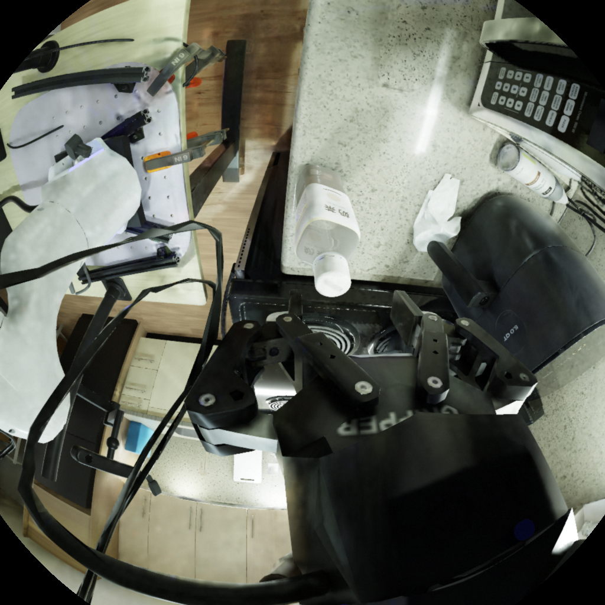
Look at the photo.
Question: Is it the black appliance at 498,243 or pixel 48,381 that's farther from the camera?
Answer: black appliance at 498,243

Question: Is it the bottle at 317,205 or the crumpled white sheet at 446,192 that's farther from the camera?
Answer: crumpled white sheet

Question: Is it pixel 319,79 or pixel 405,243 that's farther from the camera?
Answer: pixel 405,243

Question: Is it pixel 327,87 or pixel 507,251 that's farther from the camera?
Answer: pixel 507,251

Question: Is it pixel 500,226 or pixel 87,183 that's farther from the camera?
Answer: pixel 500,226

